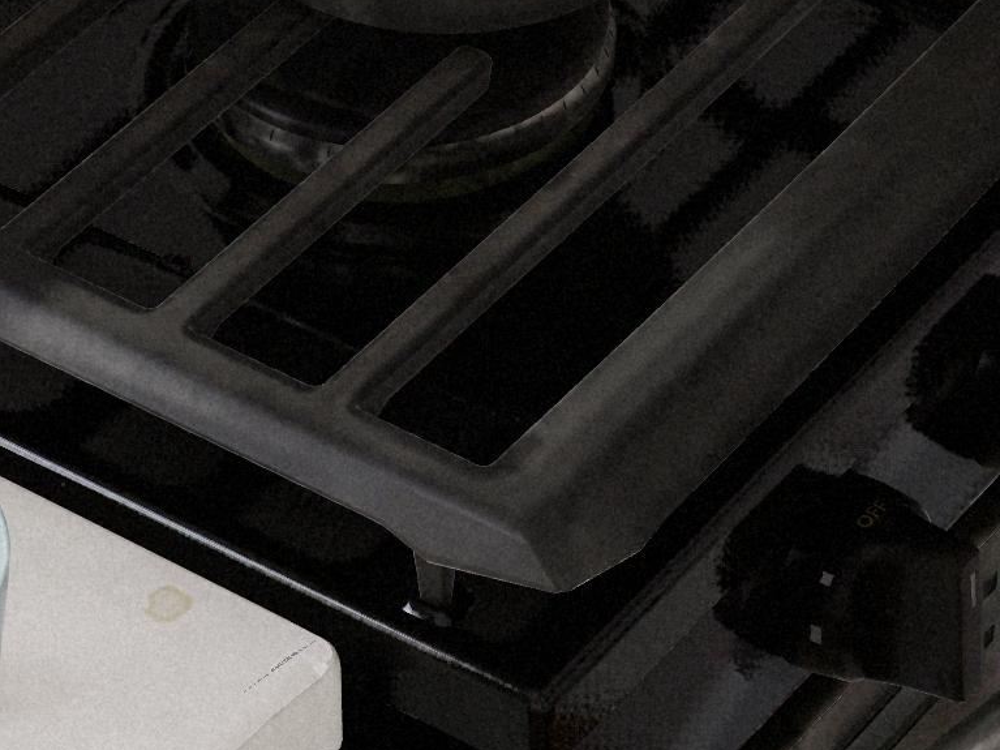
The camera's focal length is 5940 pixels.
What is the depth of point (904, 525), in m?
1.513
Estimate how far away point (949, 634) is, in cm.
151.2
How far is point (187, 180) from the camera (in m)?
1.613
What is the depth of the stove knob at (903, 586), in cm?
150.7
